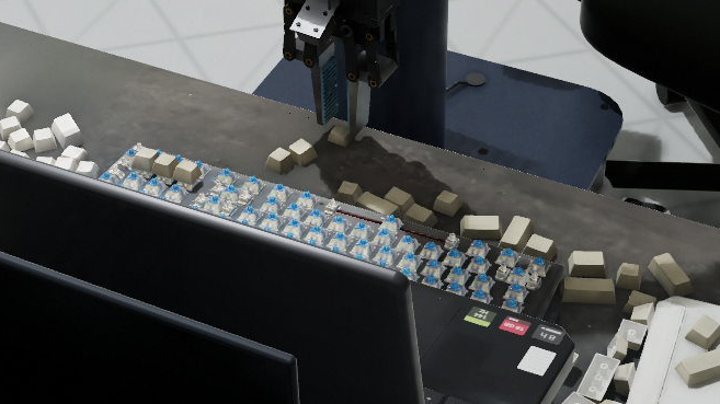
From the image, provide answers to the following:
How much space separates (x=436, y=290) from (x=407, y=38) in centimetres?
69.8

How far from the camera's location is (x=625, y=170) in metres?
2.203

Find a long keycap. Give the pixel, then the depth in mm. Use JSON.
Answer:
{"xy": [669, 274], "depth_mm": 1156}

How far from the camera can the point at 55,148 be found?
1.297 m

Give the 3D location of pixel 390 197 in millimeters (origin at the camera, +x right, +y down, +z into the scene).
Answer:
(25, -4, 1227)

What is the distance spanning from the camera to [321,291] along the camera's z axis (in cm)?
63.6

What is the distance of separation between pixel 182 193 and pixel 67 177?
21.58 inches

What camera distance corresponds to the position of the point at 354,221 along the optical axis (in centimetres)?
119.6

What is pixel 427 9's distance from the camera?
5.469 feet

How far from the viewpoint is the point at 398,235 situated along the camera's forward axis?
118.2 centimetres

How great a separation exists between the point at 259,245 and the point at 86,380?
0.090 meters

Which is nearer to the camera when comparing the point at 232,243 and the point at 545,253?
the point at 232,243

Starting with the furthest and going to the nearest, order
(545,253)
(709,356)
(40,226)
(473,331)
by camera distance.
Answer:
(545,253), (709,356), (473,331), (40,226)

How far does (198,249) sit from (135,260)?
0.151 ft

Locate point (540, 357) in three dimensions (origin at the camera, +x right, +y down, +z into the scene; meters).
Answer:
(0.114, 0.098, 0.961)

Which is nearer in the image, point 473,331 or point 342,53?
point 473,331

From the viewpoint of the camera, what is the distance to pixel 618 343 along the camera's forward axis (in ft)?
3.599

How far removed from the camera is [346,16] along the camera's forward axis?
119.1 centimetres
